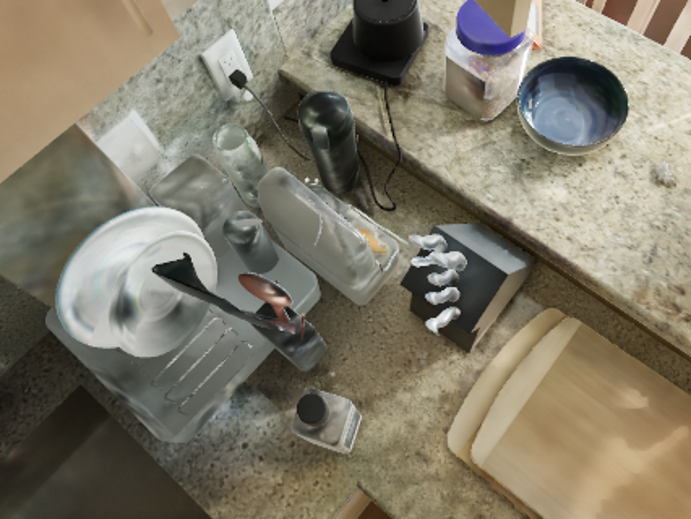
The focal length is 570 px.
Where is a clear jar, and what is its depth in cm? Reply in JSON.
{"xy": [479, 90], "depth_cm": 97.1}
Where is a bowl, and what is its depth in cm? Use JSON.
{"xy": [581, 88], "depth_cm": 103.8}
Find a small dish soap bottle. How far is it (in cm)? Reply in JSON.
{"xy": [338, 427], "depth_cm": 81.2}
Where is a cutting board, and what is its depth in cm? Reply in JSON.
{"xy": [513, 357], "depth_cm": 96.1}
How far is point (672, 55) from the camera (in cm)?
108.6
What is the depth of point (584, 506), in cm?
85.0
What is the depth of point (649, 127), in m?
1.022
